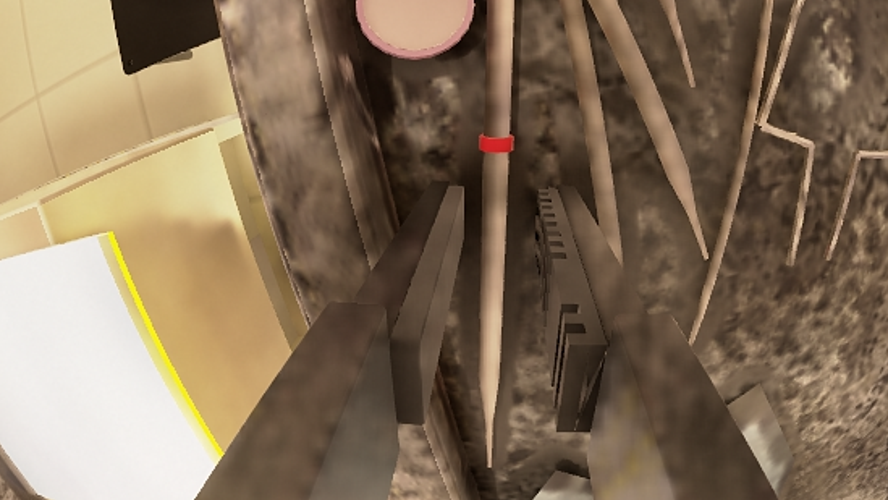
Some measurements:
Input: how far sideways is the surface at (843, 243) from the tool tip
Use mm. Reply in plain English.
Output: The sideways correction needed to align the end effector with the surface at (843, 243) is 90 millimetres to the right.
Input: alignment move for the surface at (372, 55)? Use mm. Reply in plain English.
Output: The in-plane displacement between the gripper axis and the surface at (372, 55) amounts to 27 millimetres to the left and 32 millimetres up.
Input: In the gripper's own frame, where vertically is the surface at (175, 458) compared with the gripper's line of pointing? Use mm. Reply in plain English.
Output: In the wrist camera image, the vertical offset of the surface at (175, 458) from the gripper's pointing line is 228 millimetres down.
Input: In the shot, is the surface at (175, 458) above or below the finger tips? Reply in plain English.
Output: The surface at (175, 458) appears below the finger tips in the shot.
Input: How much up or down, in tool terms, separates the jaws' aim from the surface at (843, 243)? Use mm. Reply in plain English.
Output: From the hand camera's perspective, the surface at (843, 243) is offset from the gripper centerline by 10 millimetres down.
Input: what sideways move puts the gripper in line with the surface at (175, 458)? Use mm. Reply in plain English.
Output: The off-center distance of the surface at (175, 458) from the gripper centerline is 234 millimetres to the left.
